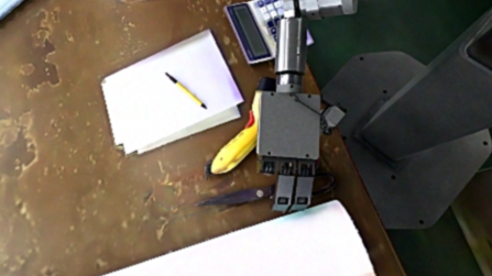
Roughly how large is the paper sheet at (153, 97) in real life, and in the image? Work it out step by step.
Real size: about 28.9 cm
Edges: (115, 115), (226, 65)
Size in the image = sqrt((226 - 115)^2 + (115 - 65)^2) = 122 px
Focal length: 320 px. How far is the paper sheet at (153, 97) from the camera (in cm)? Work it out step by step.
Depth = focal length * real size / size in the image = 320 * 28.9 / 122 = 75.8 cm
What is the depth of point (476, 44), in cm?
47.4
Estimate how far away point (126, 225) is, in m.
0.689
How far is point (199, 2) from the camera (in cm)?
83.1
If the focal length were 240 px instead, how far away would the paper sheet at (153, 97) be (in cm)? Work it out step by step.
Depth = focal length * real size / size in the image = 240 * 28.9 / 122 = 56.9 cm
